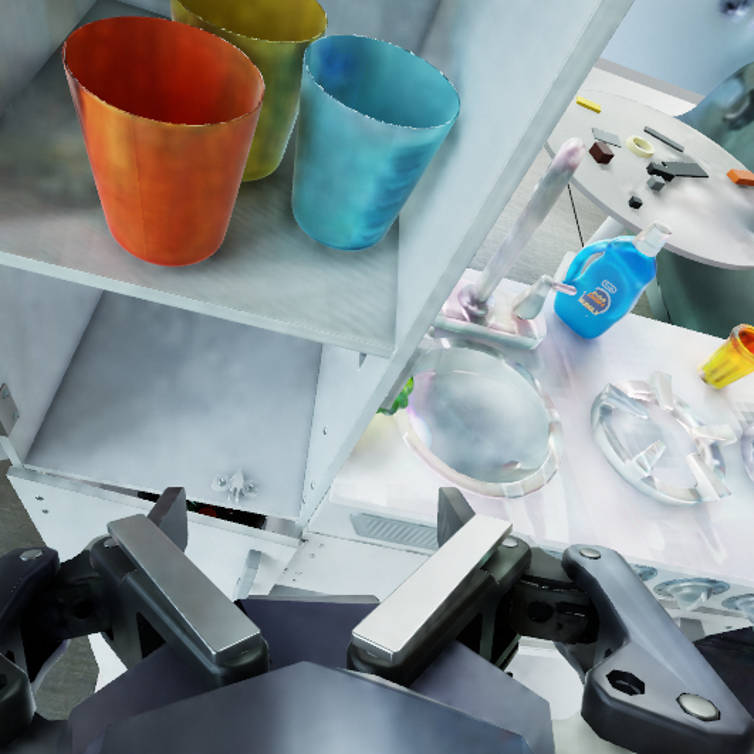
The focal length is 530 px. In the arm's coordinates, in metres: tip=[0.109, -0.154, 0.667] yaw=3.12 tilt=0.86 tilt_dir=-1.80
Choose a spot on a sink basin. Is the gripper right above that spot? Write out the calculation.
Sink basin: pixel (466, 442)
Going straight down, the gripper lands at: (204, 680)
Offset right in the image ≈ 0.216 m
Offset up in the image ≈ 0.186 m
Image right, in the arm's axes = (cos(yaw), sin(yaw)) = (cos(3.12), sin(3.12)) = (-1.000, 0.022)
Image up, in the arm's axes = (-sin(yaw), cos(yaw)) = (-0.022, -1.000)
Move = offset right × image right + offset up × image up = 0.216 × (-1.000, 0.022) + 0.186 × (-0.022, -1.000) = (-0.220, -0.181) m
New position = tip + move = (0.109, -0.154) + (-0.220, -0.181) = (-0.111, -0.335) m
Length of the move = √((-0.220)² + (-0.181)²) = 0.285 m
Lined up (within 0.02 m)? 0.285 ≥ 0.02, so no
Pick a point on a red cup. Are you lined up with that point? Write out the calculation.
Red cup: pixel (190, 146)
Going straight down, the gripper lands at: (204, 680)
Offset right in the image ≈ -0.061 m
Offset up in the image ≈ 0.118 m
Image right, in the arm's axes = (cos(yaw), sin(yaw)) = (cos(3.12), sin(3.12)) = (-1.000, 0.022)
Image up, in the arm's axes = (-sin(yaw), cos(yaw)) = (-0.022, -1.000)
Move = offset right × image right + offset up × image up = -0.061 × (-1.000, 0.022) + 0.118 × (-0.022, -1.000) = (0.058, -0.119) m
New position = tip + move = (0.109, -0.154) + (0.058, -0.119) = (0.167, -0.273) m
Length of the move = √(0.058² + (-0.119)²) = 0.132 m
Lined up (within 0.02 m)? 0.132 ≥ 0.02, so no
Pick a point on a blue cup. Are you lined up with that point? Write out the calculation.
Blue cup: pixel (354, 199)
Going straight down, the gripper lands at: (204, 680)
Offset right in the image ≈ 0.017 m
Offset up in the image ≈ 0.156 m
Image right, in the arm's axes = (cos(yaw), sin(yaw)) = (cos(3.12), sin(3.12)) = (-1.000, 0.022)
Image up, in the arm's axes = (-sin(yaw), cos(yaw)) = (-0.022, -1.000)
Move = offset right × image right + offset up × image up = 0.017 × (-1.000, 0.022) + 0.156 × (-0.022, -1.000) = (-0.020, -0.156) m
New position = tip + move = (0.109, -0.154) + (-0.020, -0.156) = (0.089, -0.310) m
Length of the move = √((-0.020)² + (-0.156)²) = 0.157 m
Lined up (within 0.02 m)? 0.157 ≥ 0.02, so no
